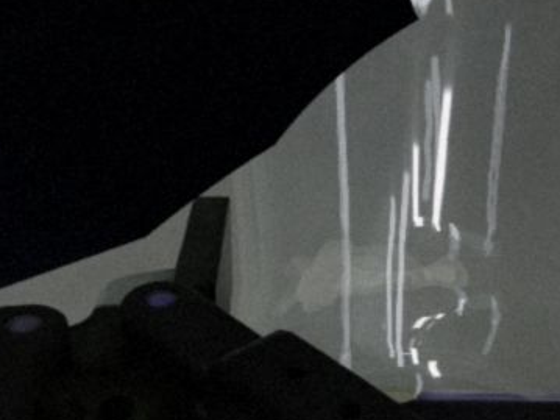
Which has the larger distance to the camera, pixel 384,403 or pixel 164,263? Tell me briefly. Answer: Pixel 164,263 sits farther back.
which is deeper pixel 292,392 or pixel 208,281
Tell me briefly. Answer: Farther: pixel 208,281
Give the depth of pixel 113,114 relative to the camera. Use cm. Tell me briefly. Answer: It's 2.0 cm away.
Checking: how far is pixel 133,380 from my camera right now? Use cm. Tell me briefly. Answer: Looks like 11.2 cm.
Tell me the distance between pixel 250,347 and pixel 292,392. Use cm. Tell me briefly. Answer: That's roughly 1.1 cm.
